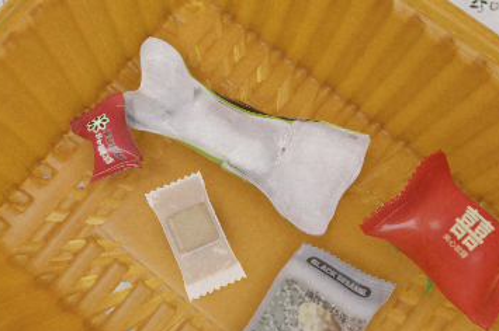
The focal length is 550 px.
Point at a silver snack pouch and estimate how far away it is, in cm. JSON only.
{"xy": [312, 192], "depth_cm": 24.7}
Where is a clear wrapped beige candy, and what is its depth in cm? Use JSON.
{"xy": [173, 201], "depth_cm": 24.5}
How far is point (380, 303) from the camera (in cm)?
23.3
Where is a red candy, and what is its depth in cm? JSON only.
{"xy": [107, 125], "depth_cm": 24.3}
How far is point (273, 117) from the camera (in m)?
0.23
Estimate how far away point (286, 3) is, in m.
0.24
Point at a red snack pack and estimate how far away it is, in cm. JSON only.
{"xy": [422, 212], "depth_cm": 21.0}
